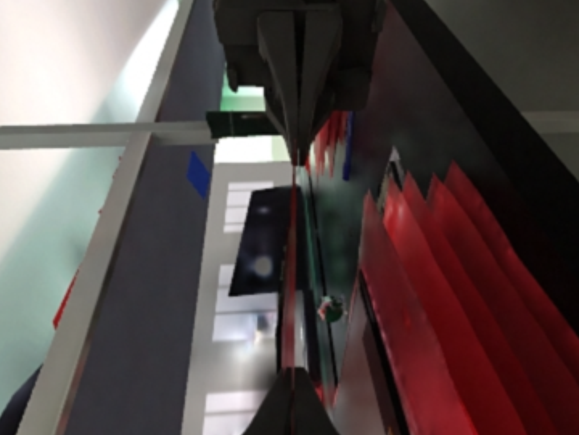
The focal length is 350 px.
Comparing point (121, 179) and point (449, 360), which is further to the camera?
point (121, 179)

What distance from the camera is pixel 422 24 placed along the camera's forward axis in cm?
32.0

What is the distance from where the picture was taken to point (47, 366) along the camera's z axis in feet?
1.558

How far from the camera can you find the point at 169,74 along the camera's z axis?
42.85 inches

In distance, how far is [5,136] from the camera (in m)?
0.873

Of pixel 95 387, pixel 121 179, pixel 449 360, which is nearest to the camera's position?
pixel 449 360

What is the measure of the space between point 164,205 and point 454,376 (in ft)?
3.225

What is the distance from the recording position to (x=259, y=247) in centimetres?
148.4

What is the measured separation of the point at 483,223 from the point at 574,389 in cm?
9.4

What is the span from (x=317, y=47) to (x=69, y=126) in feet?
2.903

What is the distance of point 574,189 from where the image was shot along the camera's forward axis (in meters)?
0.168

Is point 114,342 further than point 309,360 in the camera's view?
No

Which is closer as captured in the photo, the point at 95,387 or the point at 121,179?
the point at 95,387

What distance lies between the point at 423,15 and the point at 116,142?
2.550 feet

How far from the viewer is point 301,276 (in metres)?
1.363

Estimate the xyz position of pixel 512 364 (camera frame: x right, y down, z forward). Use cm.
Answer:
(8.3, 5.6, 12.0)

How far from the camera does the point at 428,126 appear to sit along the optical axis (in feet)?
0.882

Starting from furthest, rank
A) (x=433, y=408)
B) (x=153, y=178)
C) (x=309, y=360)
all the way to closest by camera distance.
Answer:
1. (x=309, y=360)
2. (x=153, y=178)
3. (x=433, y=408)

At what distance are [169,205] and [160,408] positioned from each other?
1.844 feet

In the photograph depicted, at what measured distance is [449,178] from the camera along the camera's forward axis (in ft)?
0.743

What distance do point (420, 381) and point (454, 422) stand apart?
0.083ft

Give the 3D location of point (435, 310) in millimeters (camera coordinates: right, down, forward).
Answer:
(69, 45, 157)

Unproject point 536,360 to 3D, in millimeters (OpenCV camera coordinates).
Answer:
(101, 59, 131)
